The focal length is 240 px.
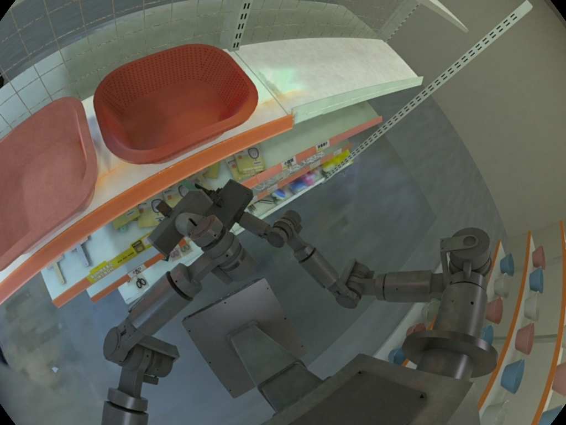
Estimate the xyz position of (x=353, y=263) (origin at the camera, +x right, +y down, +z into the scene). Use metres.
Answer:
(0.242, 0.175, 0.770)

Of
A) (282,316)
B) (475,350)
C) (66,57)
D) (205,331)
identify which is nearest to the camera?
(475,350)

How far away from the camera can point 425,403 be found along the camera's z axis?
21.3cm

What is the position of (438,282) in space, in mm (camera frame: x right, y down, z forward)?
(441, 199, 549)

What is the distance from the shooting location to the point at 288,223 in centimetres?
65.5

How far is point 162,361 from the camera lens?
39.2 cm

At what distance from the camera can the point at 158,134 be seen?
40.4 centimetres

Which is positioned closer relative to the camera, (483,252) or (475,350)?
(475,350)

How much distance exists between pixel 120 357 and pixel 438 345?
592 mm

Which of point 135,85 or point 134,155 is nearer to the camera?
point 134,155

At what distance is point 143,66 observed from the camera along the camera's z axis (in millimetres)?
355

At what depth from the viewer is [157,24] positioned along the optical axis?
0.504 meters

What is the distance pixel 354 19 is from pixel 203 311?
5.663 feet

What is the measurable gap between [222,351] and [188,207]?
93.9cm

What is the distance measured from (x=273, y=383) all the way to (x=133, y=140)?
2.179 feet

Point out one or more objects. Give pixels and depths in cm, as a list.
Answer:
- red-orange basket (202, 88): 46.6 cm
- yellow-green packet (230, 159): 84.0 cm

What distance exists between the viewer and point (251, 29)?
61.0 cm

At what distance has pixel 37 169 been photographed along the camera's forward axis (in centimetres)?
29.0
